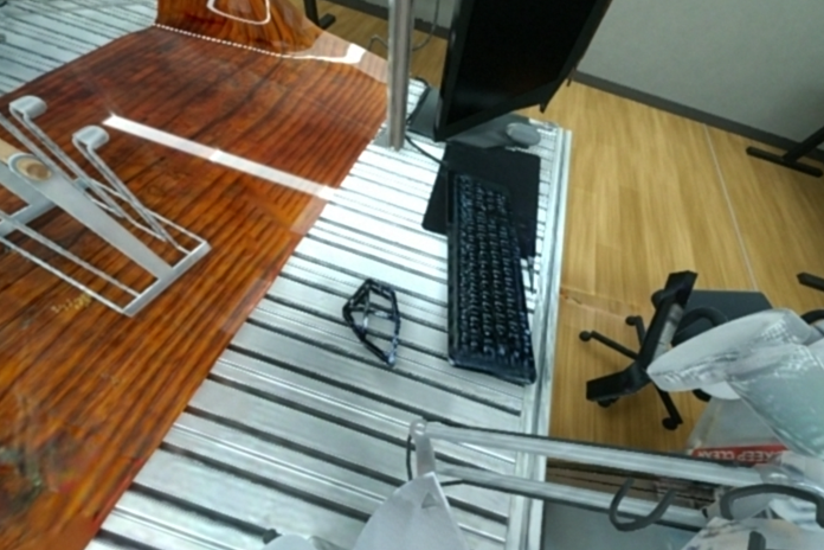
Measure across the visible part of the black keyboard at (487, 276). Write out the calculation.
Actual size ≈ 12.6 cm
Opposite edges: (447, 277), (523, 276)
Apparent size = √((523 − 447)² + (277 − 276)²) = 76 px
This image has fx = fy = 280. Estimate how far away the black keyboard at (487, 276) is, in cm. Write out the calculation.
Depth = focal length × actual size ÷ apparent size = 280 × 12.6 ÷ 76 = 46.4 cm
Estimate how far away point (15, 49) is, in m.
0.561
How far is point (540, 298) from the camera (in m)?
0.468
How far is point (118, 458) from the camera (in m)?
0.300
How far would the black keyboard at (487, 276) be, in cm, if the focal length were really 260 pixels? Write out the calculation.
Depth = focal length × actual size ÷ apparent size = 260 × 12.6 ÷ 76 = 43.1 cm
